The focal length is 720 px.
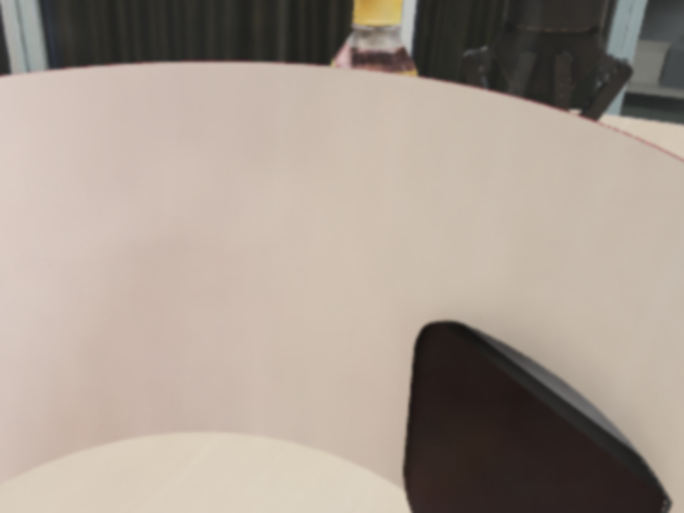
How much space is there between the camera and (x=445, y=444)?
0.063m

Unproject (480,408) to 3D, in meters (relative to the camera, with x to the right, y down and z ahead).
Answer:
(0.011, 0.012, 0.057)

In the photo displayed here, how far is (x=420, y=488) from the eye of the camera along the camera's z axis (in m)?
0.068

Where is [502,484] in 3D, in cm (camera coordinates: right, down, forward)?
(1.2, 1.7, 5.5)

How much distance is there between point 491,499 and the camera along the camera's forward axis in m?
0.057

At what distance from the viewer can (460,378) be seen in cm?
6.0

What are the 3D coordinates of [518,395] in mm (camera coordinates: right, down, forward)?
(13, 10, 52)

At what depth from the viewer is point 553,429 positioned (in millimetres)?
49

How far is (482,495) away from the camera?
58 millimetres

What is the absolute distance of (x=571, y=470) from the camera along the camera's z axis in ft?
0.157

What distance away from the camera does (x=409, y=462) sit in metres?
0.070

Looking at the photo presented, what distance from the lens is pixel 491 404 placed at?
56mm
